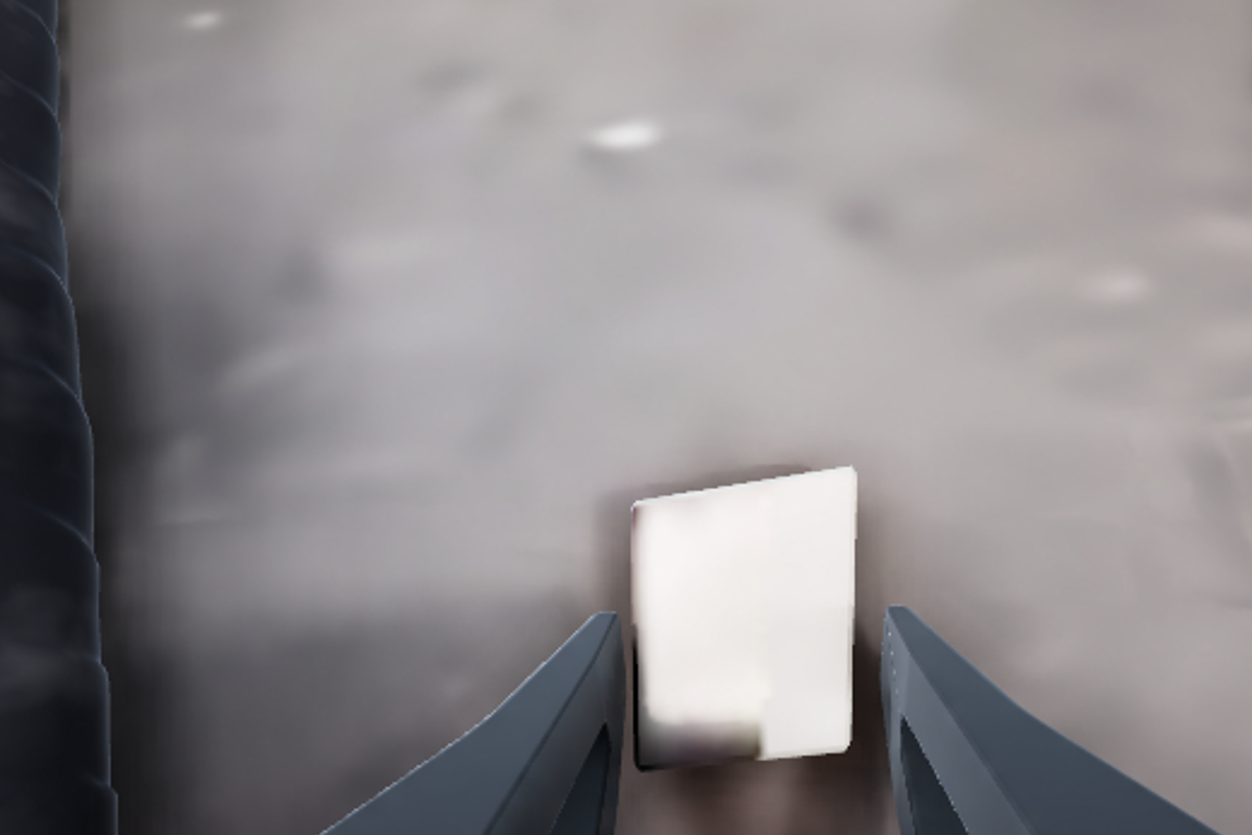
* **the white block at (709, 689) camera distance:** 11.0 centimetres
* **the white block at (709, 689) - width:** 3.0 centimetres
